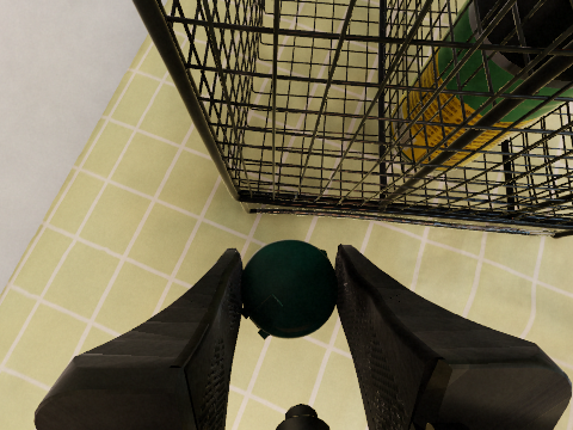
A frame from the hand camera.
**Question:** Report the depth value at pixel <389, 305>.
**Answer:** 7.3 cm

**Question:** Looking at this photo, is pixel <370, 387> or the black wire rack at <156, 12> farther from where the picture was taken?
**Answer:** pixel <370, 387>

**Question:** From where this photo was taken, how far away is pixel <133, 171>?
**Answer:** 22.3 cm

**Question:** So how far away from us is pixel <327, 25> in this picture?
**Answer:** 25.9 cm

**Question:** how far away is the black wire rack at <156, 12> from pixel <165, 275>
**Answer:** 18.5 cm

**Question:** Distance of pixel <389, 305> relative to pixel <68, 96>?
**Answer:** 24.1 cm

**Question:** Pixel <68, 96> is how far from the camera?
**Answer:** 19.9 cm

